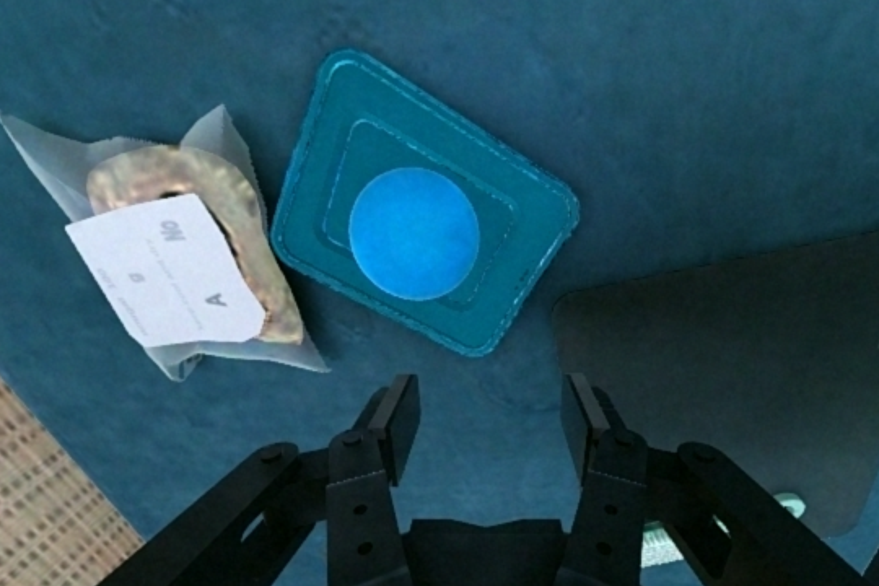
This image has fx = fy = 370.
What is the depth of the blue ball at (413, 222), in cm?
16.3
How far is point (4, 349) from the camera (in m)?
0.250
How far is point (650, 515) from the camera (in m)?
0.097
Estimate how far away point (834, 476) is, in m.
0.312
